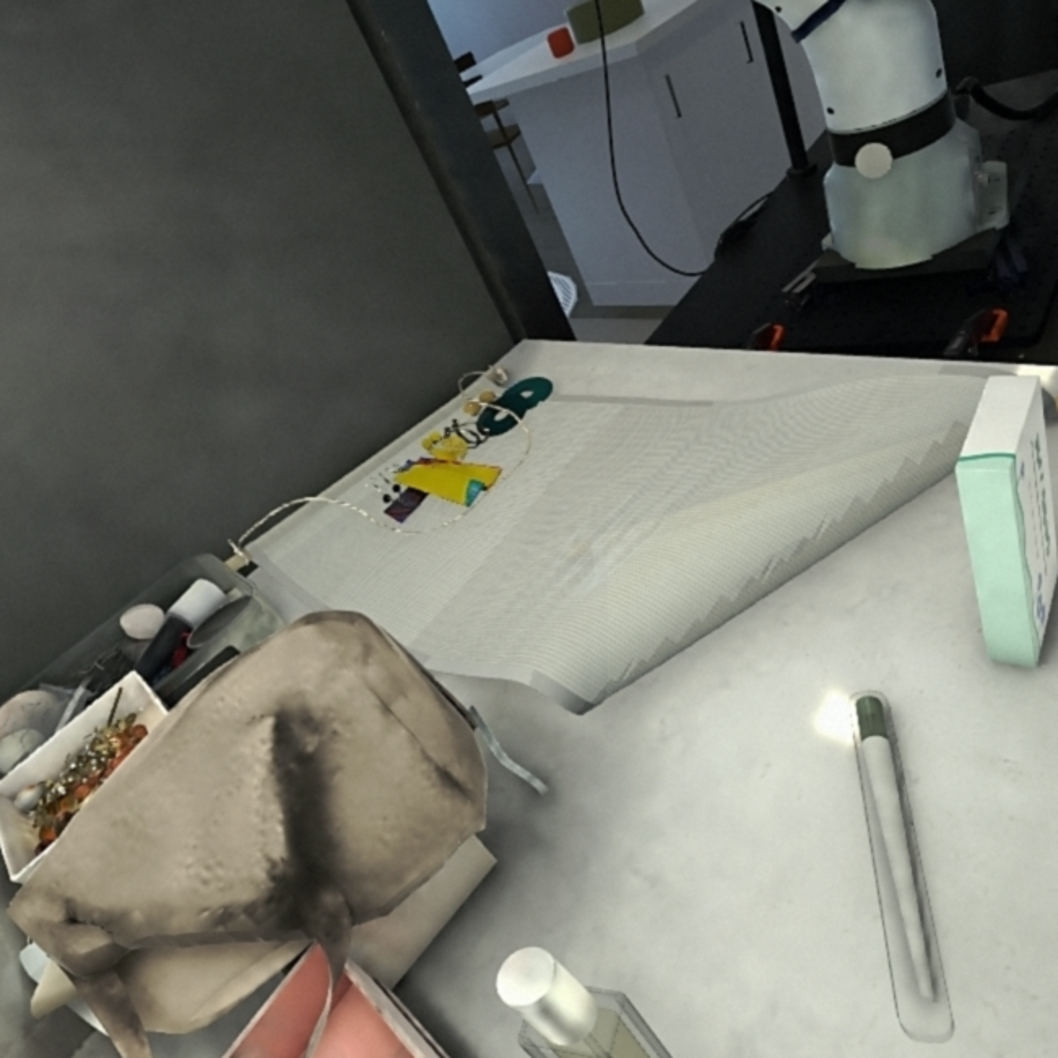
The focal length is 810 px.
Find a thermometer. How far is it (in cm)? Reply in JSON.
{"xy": [893, 862], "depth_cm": 32.1}
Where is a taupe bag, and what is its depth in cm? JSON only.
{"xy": [220, 876], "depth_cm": 30.6}
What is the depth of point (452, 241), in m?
0.863
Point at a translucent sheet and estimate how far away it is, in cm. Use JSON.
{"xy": [590, 569], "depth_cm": 48.9}
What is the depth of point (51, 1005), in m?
0.345
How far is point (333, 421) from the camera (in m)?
0.800
